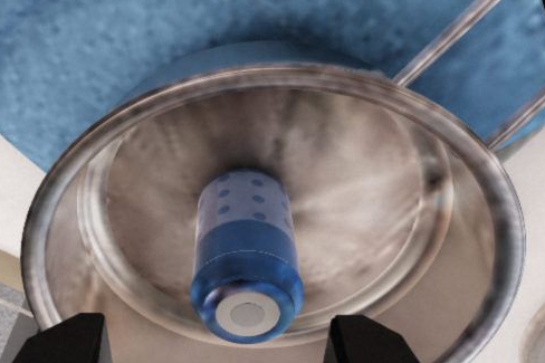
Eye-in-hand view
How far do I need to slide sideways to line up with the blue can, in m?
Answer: right by 0.003 m
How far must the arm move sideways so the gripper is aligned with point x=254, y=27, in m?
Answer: right by 0.008 m
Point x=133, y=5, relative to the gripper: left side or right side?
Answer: left
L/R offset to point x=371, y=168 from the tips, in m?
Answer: right by 0.035 m
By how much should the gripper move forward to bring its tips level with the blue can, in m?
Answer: 0.011 m
